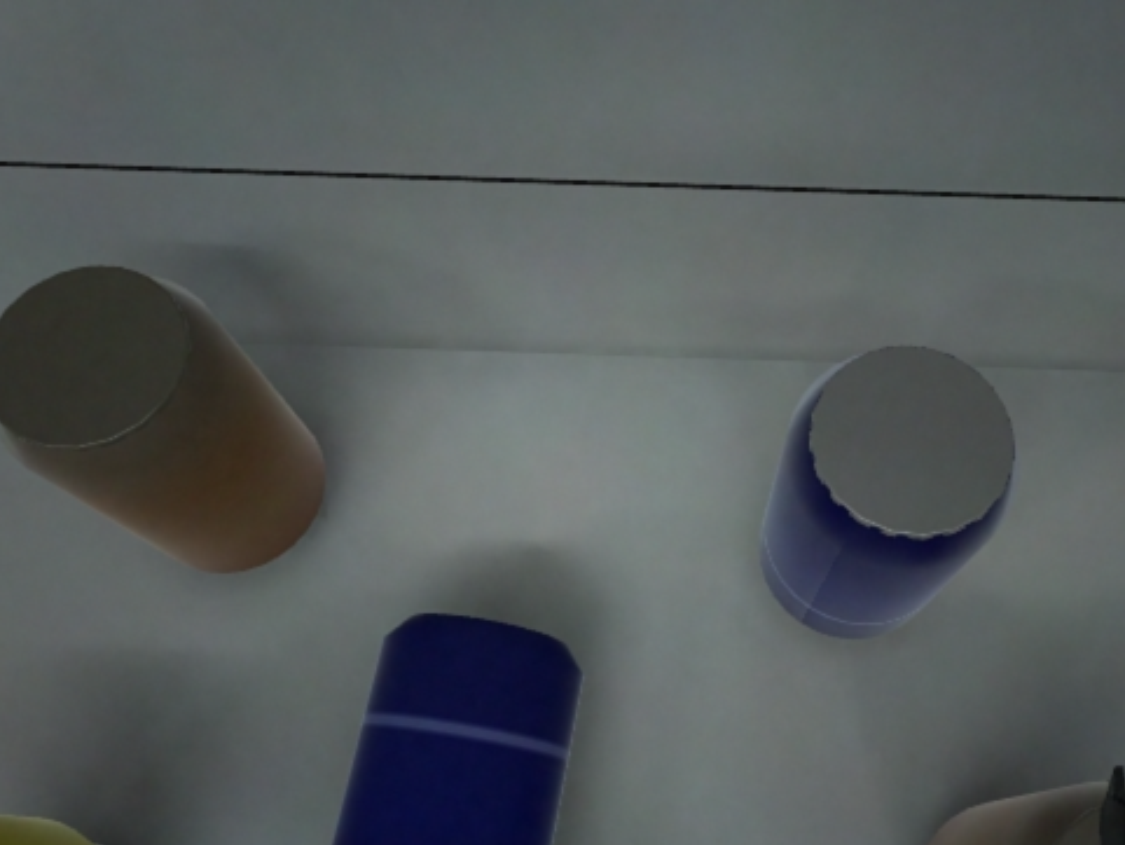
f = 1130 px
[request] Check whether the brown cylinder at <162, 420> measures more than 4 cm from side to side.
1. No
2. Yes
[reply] 2.
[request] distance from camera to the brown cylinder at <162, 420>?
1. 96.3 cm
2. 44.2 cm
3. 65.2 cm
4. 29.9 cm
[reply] 4.
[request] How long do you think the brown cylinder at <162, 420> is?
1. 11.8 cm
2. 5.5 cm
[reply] 1.
